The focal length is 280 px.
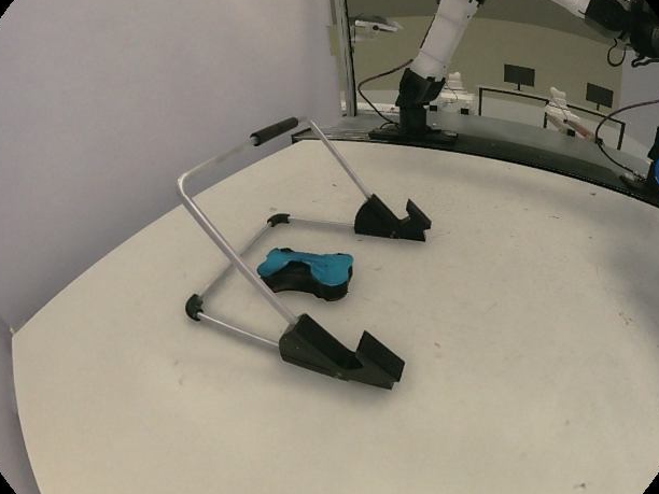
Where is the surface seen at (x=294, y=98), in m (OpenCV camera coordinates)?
(-0.094, -0.397, 0.660)

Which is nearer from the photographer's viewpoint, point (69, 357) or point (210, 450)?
point (210, 450)

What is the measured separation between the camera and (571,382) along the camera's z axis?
113mm

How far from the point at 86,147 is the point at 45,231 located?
0.138 meters

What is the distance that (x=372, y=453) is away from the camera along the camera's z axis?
0.369 feet

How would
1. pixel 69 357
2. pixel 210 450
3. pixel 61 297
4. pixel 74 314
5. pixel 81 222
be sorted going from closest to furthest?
pixel 210 450 → pixel 69 357 → pixel 74 314 → pixel 61 297 → pixel 81 222

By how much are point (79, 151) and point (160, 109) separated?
16.0 cm

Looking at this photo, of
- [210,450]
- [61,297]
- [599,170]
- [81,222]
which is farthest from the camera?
[599,170]

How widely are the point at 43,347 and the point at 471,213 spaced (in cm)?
50.8

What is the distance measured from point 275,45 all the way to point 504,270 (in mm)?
675

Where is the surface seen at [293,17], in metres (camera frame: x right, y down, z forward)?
(-0.096, -0.611, 0.552)

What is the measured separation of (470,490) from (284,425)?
106mm

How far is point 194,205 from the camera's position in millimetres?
123

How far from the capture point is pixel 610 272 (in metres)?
0.174

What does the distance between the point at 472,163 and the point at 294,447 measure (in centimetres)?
47.3

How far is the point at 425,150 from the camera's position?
487 millimetres

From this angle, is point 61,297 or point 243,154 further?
point 243,154

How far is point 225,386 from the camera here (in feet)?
0.496

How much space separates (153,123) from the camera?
0.367m

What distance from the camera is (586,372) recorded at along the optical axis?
0.373 feet

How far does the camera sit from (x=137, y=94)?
0.322 m

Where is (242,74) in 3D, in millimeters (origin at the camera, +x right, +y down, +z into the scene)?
(-188, -372, 495)

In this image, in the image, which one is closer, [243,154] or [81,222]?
[81,222]
